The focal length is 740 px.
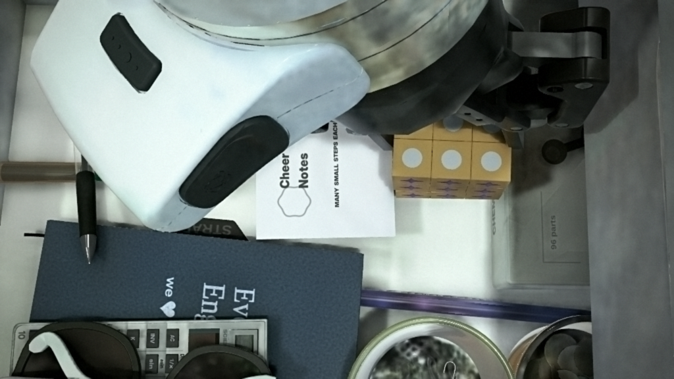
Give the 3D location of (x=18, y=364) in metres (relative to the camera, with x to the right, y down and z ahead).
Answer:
(-0.162, 0.089, 0.374)

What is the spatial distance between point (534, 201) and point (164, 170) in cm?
27.5

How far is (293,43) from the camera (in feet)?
0.510

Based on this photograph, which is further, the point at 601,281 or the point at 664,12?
the point at 601,281

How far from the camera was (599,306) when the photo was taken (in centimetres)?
32.4

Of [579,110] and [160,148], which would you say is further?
[579,110]

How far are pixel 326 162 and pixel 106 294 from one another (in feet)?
0.462

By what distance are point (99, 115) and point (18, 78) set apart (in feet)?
1.028

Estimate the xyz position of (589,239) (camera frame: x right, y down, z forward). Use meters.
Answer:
(0.117, 0.023, 0.340)

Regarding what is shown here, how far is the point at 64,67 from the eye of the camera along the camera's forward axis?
18.9cm

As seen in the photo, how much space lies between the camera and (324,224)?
15.97 inches

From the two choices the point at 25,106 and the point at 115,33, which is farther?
the point at 25,106

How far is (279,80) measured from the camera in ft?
0.521

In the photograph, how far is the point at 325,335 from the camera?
0.396 metres

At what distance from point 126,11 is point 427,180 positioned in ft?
0.676

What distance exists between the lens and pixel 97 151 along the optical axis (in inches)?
7.20

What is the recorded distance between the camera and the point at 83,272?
406 millimetres
